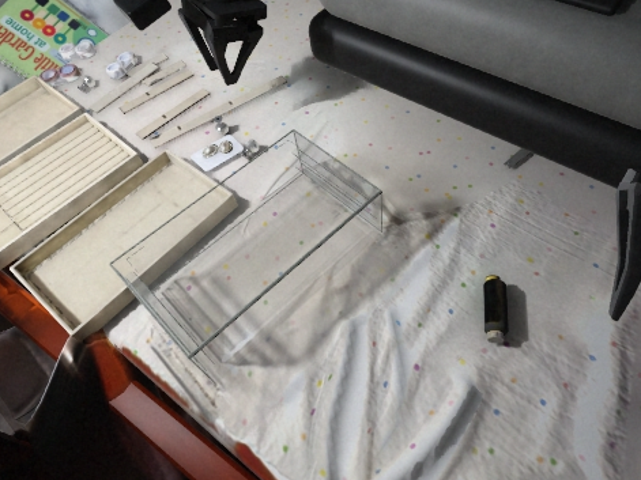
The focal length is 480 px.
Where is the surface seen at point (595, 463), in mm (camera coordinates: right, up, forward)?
(232, -188, 389)

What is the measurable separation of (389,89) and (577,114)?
0.723 ft

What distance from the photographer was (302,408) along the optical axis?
0.446 meters

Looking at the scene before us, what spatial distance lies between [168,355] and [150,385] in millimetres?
84

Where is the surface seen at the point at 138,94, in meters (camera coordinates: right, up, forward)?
(-0.273, 0.220, 0.731)

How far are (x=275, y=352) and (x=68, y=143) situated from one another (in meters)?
0.428

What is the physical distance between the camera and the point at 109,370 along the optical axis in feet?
1.671

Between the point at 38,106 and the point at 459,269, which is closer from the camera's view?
the point at 459,269

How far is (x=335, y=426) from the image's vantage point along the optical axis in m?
0.428

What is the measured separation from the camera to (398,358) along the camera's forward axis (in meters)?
0.454

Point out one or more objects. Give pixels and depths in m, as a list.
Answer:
- clear plastic case (267, 206): 0.484 m
- white earring card (218, 150): 0.639 m
- long beige divider (199, 120): 0.677 m
- beige ribbed tray (33, 199): 0.616 m
- medium beige divider (180, 79): 0.733 m
- black thread spool (493, 297): 0.457 m

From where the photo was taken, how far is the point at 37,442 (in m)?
0.523

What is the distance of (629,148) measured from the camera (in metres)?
0.437

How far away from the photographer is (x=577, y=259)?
0.493 meters

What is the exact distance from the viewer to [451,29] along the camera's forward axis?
474 mm

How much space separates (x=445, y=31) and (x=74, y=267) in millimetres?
485

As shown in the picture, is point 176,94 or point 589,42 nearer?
point 589,42

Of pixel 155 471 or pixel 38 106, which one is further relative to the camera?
pixel 38 106
